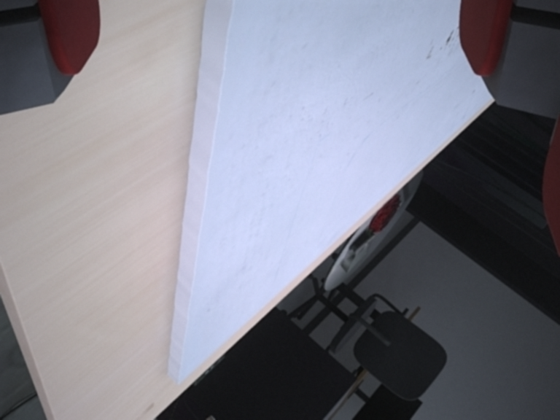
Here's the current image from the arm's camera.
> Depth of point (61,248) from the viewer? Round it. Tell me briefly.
About 30 centimetres.
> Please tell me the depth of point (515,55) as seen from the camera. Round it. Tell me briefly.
Around 11 centimetres.
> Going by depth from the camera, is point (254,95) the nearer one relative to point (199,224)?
Yes
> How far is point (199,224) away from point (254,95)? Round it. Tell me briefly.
Approximately 10 centimetres.
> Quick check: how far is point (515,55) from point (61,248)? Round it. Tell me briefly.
Straight line: 25 centimetres.
